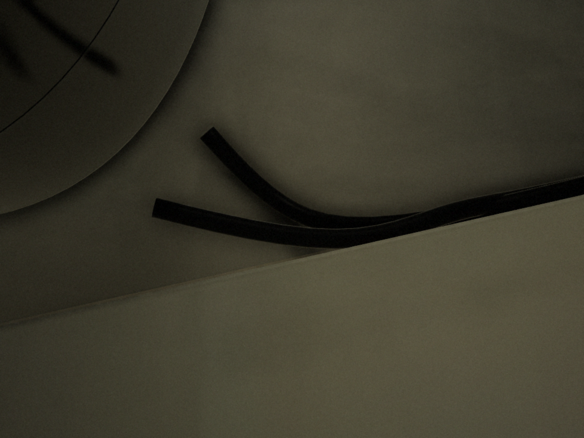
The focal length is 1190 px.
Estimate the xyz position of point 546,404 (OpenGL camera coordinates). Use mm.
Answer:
(53, -38, -246)

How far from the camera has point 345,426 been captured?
245 millimetres

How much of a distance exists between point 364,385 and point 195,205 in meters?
0.119

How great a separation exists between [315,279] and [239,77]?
0.120 metres

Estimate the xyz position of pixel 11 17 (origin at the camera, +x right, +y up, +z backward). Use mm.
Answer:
(-47, 34, -199)

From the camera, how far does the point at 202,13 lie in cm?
34.2

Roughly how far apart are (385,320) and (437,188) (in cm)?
11.2

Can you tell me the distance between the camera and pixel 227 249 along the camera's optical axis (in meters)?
0.349

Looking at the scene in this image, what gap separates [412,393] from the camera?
24.6 centimetres

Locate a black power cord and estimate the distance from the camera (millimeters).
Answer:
[373, 228], 316 millimeters

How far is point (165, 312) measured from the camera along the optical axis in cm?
24.6

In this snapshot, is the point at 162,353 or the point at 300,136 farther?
the point at 300,136

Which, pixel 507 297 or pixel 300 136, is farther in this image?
pixel 300 136

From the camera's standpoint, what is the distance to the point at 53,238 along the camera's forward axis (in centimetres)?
34.8

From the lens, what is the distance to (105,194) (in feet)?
1.146

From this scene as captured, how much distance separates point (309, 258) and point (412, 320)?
0.025 m

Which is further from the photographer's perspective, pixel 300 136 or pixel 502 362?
pixel 300 136

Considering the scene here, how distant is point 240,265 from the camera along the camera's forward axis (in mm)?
349
